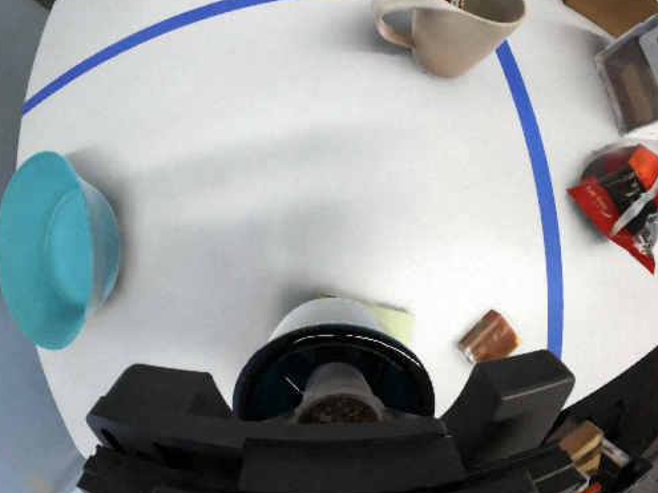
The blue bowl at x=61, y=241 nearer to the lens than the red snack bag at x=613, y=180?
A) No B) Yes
A
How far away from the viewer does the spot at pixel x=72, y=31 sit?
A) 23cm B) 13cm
A
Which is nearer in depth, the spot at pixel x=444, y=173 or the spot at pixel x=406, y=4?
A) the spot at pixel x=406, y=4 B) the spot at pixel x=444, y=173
A
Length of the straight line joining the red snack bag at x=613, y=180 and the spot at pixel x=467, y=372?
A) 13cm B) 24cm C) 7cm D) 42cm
B
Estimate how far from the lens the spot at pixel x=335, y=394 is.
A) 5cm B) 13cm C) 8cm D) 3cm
B
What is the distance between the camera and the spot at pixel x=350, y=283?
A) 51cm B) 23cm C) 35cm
B
